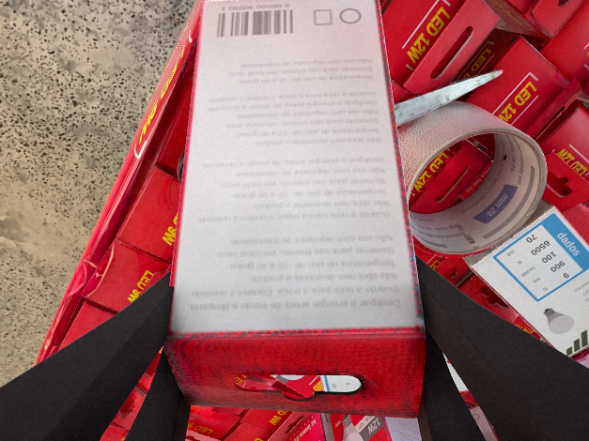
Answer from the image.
Give me the depth of the box at column 276, row 268. Answer in centimetres. Just the number. Answer: 9.5
depth from camera for point column 507, row 361
Answer in centimetres. Just the number. Answer: 6.2
Point column 476, row 68 or point column 57, row 61, which one's closer? Answer: point column 476, row 68
Point column 353, row 151 — depth in centimetres? Just the number. Answer: 10.7
